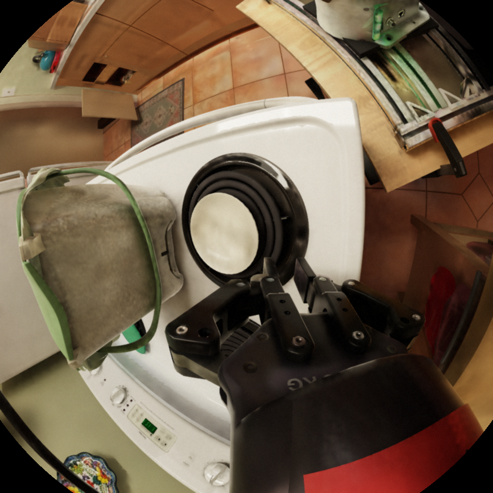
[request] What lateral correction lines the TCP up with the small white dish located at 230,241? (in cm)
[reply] 5.0 centimetres left
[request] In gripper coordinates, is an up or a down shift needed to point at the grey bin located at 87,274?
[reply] down
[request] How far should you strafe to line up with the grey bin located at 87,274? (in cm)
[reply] 21.6 centimetres left
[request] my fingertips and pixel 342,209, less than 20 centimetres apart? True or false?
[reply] true
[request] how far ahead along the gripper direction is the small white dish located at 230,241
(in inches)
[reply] 3.7 inches
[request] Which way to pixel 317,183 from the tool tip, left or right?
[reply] right
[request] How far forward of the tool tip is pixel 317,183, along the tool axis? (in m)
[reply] 0.058 metres
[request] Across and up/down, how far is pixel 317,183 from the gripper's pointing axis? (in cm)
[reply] 4.4 centimetres right, then 6.8 centimetres up
